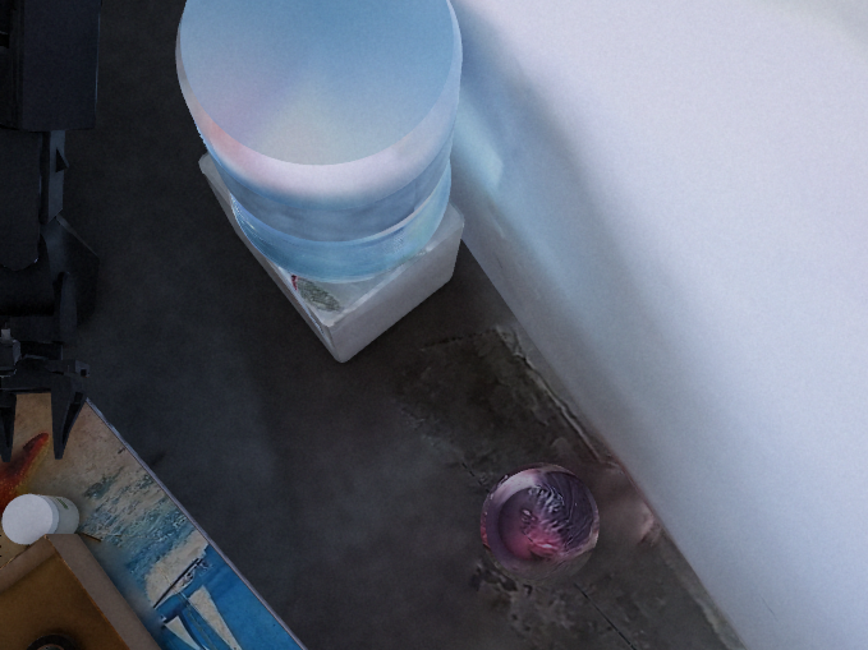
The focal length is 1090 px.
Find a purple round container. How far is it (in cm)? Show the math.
Position in the image: (529, 522)
Edges: (497, 566), (582, 481)
Span in pixels = √((582 − 497)² + (566 − 481)²) = 120 px
Actual span ≈ 18.0 cm
Depth = focal length × actual span ÷ span in pixels = 1090 × 18.0 ÷ 120 = 163.5 cm
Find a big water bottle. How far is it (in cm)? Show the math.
Position in the image: (306, 41)
Edges: (207, 149), (461, 39)
Span in pixels = √((461 − 207)² + (149 − 39)²) = 277 px
Actual span ≈ 25.8 cm
Depth = focal length × actual span ÷ span in pixels = 1090 × 25.8 ÷ 277 = 101.5 cm
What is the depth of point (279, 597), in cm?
165.3
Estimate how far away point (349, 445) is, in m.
1.707
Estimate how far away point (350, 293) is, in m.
1.411
